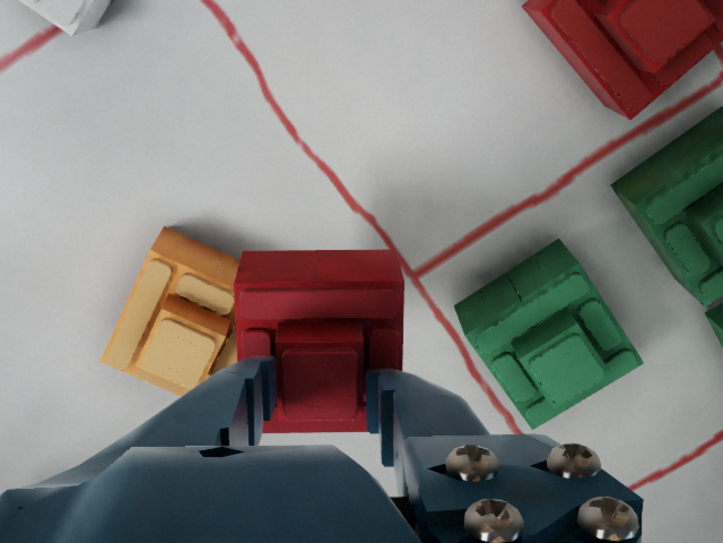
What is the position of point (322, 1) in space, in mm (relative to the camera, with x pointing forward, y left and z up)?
(205, 9, 62)

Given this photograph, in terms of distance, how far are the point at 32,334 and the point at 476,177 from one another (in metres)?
0.12

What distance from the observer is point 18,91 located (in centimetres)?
20.8

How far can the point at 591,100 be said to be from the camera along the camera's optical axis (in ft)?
0.70

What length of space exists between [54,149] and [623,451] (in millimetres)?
172

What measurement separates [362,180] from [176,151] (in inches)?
1.81

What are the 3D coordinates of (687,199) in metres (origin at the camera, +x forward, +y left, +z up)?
(0.202, -0.074, 0.016)

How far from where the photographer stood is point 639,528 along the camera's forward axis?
0.08m

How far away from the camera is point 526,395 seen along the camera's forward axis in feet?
0.71

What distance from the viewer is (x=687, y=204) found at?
0.20 m

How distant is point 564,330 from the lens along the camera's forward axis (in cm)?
20.3

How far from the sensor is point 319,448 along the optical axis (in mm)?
92

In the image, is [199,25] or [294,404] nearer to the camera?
[294,404]

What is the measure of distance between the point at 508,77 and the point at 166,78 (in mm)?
82

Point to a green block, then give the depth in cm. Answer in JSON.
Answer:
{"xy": [717, 242], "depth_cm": 19.7}

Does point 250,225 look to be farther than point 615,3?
Yes

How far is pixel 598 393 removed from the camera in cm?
24.2

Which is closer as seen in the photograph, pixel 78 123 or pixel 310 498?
pixel 310 498
